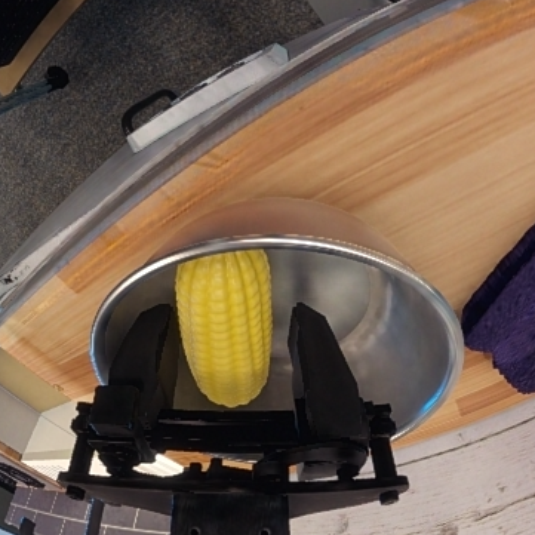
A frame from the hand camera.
State whether the spot at (440, 199) appears left or right of the gripper.
Answer: right
Quick sanity check: is the spot at (217, 97) closer than 10 inches to the end effector tips? Write 1 for yes and 0 for no.
Answer: 1
